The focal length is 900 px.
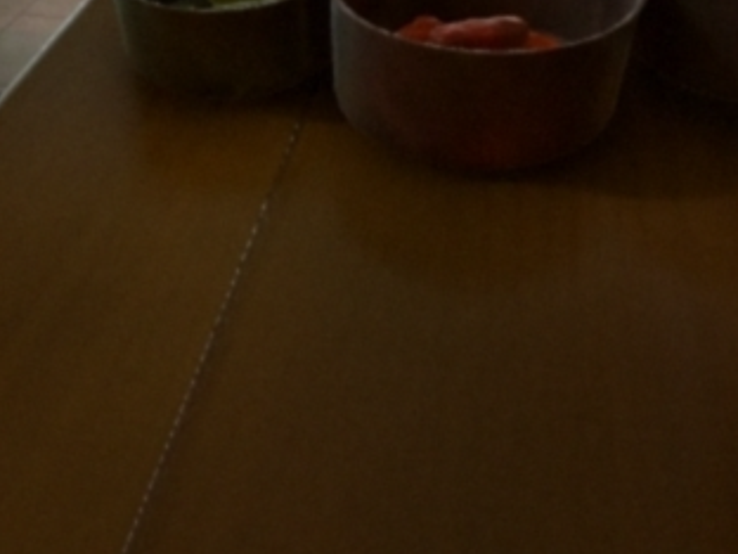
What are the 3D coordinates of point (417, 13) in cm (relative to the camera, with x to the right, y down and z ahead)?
(1.3, -7.3, 24.5)

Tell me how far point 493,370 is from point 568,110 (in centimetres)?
6.4

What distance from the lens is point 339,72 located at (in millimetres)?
209

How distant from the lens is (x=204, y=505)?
143 millimetres

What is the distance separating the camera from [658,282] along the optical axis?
18.1 centimetres

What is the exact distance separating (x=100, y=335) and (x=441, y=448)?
0.066m

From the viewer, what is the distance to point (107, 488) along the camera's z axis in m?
0.145

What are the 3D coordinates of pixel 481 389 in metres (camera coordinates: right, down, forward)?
(0.019, 0.019, 0.161)

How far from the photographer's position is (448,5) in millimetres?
246

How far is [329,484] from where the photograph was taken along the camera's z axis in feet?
0.482

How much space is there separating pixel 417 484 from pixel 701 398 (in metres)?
0.051

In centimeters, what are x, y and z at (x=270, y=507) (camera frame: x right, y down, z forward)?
(-1.6, 3.5, 14.4)

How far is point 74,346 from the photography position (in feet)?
0.542

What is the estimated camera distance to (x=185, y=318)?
0.171m

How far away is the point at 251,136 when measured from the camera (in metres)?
0.213
